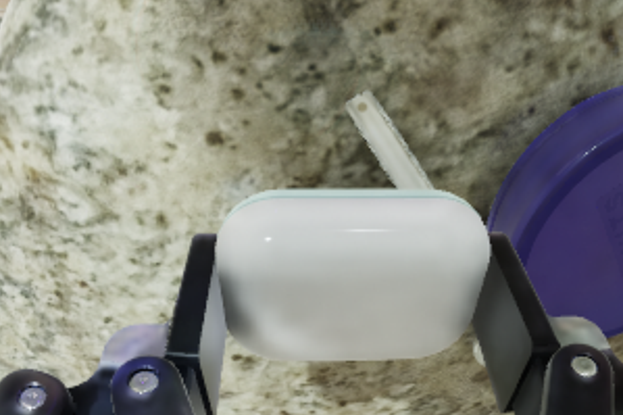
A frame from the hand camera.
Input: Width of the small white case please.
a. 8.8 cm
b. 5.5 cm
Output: b.
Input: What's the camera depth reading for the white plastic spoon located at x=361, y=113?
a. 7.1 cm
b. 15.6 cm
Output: b.
